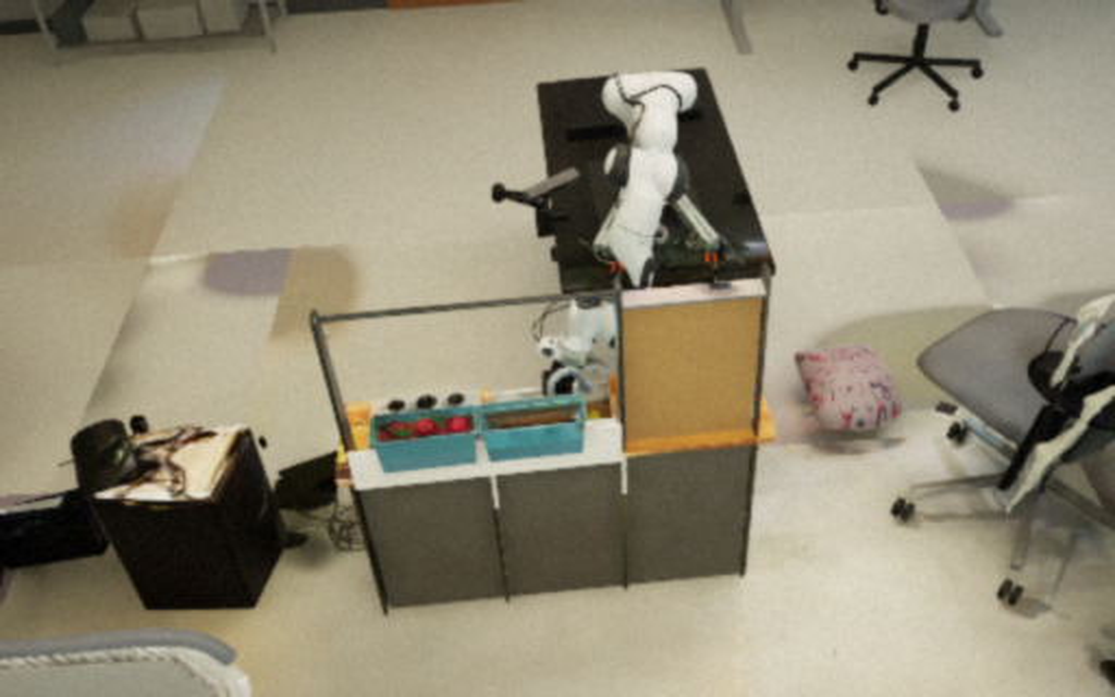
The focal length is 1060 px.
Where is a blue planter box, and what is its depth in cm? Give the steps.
Position in the image: (525, 438)
Endpoints: (485, 447), (583, 437)
Size in the image = sqrt((583 - 485)^2 + (447 - 437)^2) = 99 px
Physical size ≈ 23.8 cm
Distance from the camera = focal length * physical size / size in the image = 1060 * 23.8 / 99 = 254.8 cm
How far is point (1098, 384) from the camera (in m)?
2.553
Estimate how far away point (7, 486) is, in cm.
349.4
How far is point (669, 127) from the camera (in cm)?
267.1
